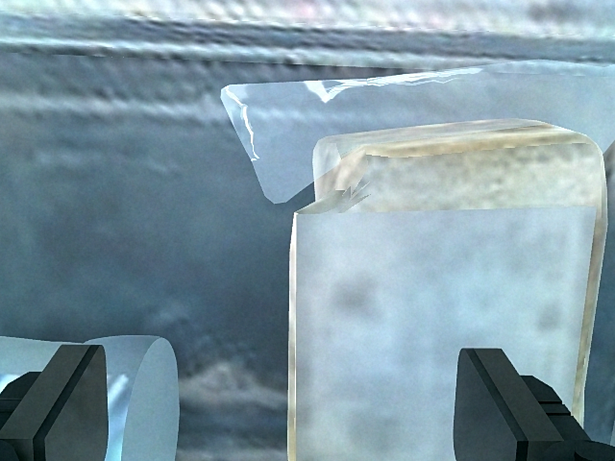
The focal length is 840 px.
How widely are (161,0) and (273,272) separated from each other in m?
0.084

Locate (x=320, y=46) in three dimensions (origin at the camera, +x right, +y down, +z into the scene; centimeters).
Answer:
(0.3, -4.7, 21.7)

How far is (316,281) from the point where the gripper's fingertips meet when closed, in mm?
52

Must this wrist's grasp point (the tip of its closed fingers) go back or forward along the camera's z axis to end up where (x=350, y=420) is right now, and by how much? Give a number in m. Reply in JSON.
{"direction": "forward", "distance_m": 0.061}

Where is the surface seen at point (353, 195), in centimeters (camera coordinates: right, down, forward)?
(1.1, -0.8, 19.6)

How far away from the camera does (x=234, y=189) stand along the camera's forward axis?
0.237m

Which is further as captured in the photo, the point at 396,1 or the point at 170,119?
the point at 170,119

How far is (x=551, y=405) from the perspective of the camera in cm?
13.5

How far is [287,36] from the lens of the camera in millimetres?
212

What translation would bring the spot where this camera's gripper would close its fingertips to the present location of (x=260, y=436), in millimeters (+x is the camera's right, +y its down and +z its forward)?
(-10, 35, 115)

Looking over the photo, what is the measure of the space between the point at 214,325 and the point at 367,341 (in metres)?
0.063

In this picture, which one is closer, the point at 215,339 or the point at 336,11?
the point at 336,11

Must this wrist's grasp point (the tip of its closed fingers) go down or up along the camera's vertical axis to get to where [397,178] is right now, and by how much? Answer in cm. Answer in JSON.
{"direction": "up", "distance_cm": 4.2}

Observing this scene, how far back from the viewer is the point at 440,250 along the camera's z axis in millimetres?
198

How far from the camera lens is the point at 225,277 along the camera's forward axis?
247mm

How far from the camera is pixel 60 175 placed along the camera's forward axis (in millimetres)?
235

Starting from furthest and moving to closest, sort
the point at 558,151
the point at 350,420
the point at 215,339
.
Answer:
the point at 215,339, the point at 350,420, the point at 558,151

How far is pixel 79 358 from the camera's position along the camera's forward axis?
0.140m

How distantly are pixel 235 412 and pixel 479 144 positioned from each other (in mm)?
120

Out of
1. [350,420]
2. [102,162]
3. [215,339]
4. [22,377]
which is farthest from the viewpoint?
[215,339]

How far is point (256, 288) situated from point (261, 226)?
0.065ft

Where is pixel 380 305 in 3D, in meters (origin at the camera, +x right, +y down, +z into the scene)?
(0.017, 0.018, 0.202)

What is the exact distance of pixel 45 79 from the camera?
0.741 ft

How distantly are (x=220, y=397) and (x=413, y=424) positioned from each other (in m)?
0.072

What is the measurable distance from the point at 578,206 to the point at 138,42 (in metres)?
0.117

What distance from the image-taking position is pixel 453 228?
19.6 centimetres
